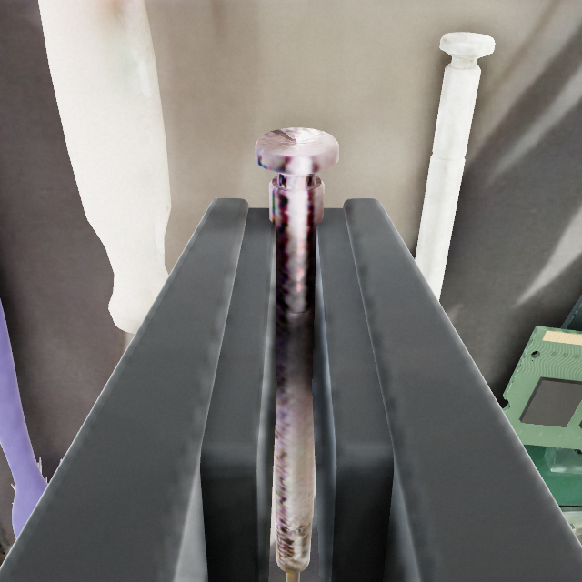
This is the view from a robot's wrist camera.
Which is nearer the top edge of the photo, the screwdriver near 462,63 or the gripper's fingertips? the screwdriver near 462,63
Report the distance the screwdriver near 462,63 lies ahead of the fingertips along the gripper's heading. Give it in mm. 36
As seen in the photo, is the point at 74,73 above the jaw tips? yes
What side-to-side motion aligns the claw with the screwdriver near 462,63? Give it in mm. right: 25
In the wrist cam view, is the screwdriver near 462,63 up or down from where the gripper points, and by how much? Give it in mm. up: 22
